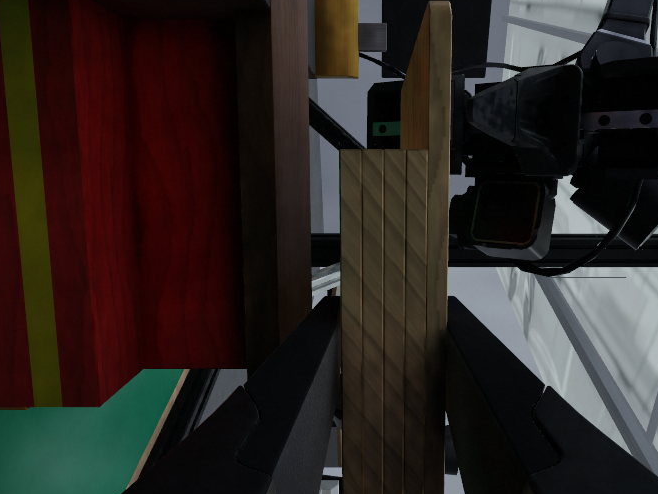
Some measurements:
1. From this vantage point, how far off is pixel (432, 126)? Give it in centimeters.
9.4 centimetres
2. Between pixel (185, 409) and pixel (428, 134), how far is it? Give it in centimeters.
41.7 centimetres
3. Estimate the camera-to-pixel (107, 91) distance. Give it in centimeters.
12.2 centimetres
